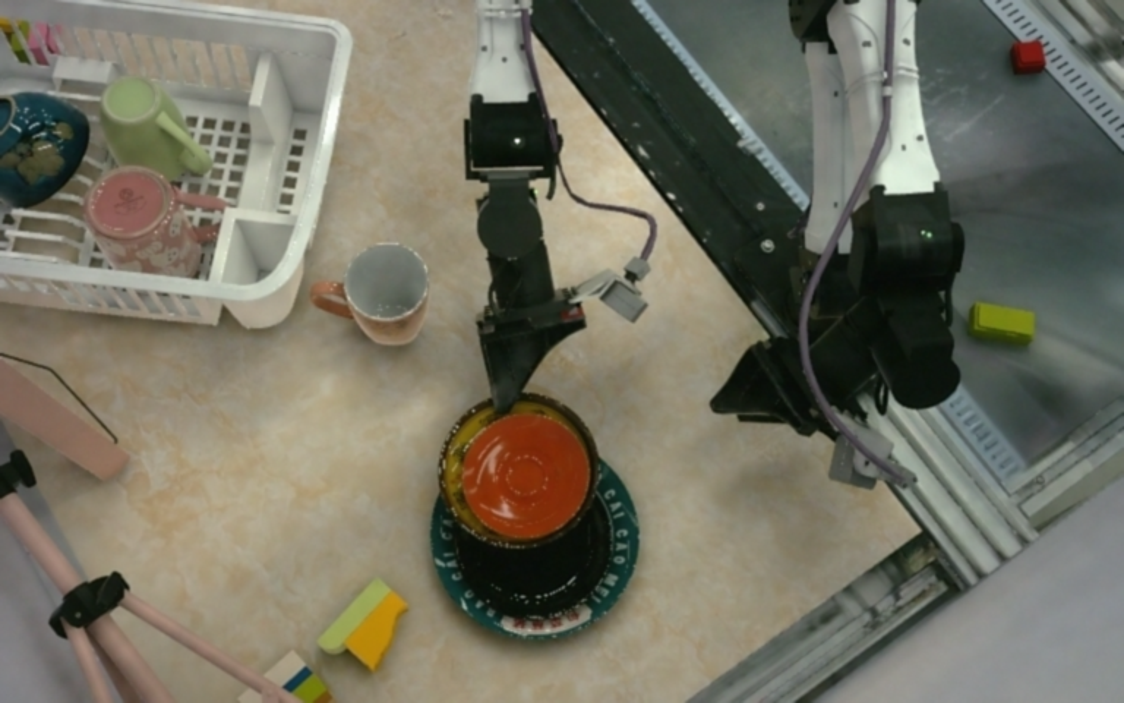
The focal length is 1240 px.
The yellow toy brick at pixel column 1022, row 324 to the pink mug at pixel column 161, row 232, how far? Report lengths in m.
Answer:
0.88 m
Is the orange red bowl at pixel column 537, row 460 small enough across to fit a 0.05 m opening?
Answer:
nope
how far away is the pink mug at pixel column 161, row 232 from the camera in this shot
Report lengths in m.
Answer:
1.18 m
